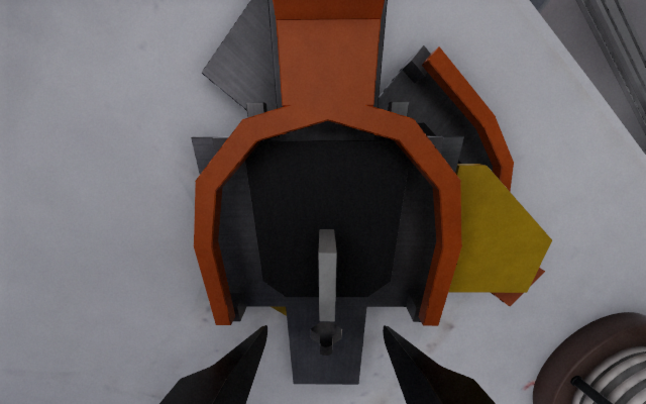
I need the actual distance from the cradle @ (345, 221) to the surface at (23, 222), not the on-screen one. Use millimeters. 133 mm
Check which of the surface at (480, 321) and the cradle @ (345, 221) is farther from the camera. The surface at (480, 321)
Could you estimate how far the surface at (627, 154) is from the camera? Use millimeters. 102 mm
